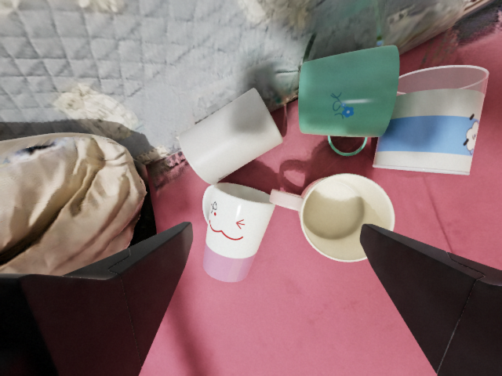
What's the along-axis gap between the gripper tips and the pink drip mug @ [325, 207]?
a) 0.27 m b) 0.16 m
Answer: b) 0.16 m
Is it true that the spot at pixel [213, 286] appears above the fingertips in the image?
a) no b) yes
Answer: a) no
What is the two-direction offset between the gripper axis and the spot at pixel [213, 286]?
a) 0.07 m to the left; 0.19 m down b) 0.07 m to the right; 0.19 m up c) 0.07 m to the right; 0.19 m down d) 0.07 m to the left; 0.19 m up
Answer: a) 0.07 m to the left; 0.19 m down
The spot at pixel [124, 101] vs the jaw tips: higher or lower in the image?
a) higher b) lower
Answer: a) higher
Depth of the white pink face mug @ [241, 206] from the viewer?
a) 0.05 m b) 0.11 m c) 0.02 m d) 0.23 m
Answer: d) 0.23 m
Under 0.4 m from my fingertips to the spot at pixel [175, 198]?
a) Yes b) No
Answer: a) Yes
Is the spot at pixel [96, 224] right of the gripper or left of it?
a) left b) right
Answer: a) left
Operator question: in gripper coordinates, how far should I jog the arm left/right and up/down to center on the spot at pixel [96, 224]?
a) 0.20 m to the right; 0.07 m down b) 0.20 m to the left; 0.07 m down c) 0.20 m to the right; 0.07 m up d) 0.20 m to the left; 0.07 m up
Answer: b) 0.20 m to the left; 0.07 m down
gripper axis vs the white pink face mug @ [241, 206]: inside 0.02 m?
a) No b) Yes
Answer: a) No
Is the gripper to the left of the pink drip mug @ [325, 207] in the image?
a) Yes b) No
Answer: a) Yes
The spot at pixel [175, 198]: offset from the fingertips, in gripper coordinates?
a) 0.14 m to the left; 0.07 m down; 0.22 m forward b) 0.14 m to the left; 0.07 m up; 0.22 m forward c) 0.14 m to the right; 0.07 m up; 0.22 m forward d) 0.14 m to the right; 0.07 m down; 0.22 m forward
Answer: a) 0.14 m to the left; 0.07 m down; 0.22 m forward
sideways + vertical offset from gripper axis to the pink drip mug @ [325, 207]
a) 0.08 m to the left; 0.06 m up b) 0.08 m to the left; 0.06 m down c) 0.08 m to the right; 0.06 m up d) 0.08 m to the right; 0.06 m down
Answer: d) 0.08 m to the right; 0.06 m down
